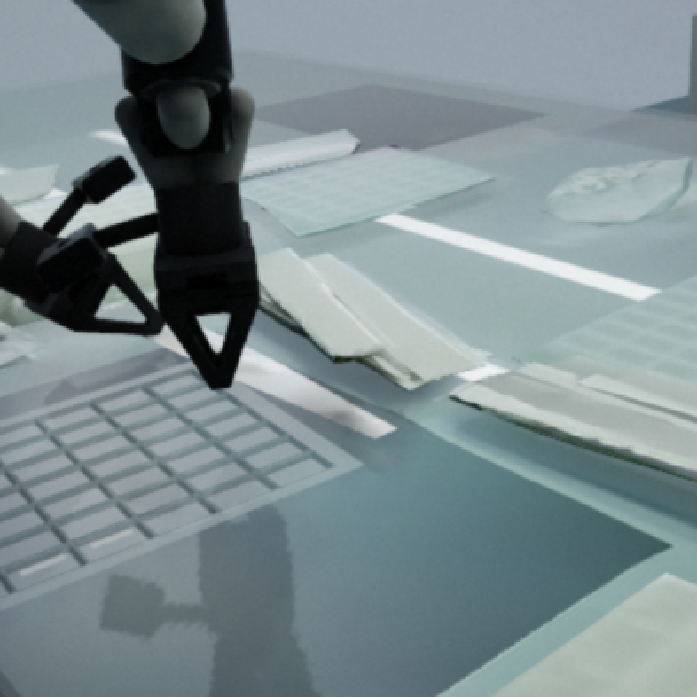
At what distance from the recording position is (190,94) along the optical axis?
26.41 inches

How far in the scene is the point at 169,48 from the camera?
2.046 ft

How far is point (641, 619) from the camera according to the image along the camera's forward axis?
1.833 feet

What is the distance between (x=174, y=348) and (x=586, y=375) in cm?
33.6

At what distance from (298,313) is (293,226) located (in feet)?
0.915

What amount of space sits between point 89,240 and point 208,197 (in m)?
0.083

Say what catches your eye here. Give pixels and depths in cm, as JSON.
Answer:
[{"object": "long white strip", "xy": [272, 373], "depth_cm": 90.1}, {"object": "pale square grid sheet", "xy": [407, 185], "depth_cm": 136.2}]

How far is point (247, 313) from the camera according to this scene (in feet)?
2.586

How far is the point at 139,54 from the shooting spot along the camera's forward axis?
0.627 meters

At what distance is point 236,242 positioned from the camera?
785mm

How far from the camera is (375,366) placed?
0.888 metres

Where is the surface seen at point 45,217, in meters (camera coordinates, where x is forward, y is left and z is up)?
(1.215, 0.311, 0.136)

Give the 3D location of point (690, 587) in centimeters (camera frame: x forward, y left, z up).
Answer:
(57.8, -16.9, -11.8)

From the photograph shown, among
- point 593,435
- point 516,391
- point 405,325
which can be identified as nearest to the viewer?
point 593,435

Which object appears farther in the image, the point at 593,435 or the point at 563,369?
the point at 563,369

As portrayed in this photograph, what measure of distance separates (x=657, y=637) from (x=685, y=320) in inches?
17.19

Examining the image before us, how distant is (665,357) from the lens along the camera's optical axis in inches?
34.22

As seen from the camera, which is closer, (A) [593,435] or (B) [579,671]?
(B) [579,671]
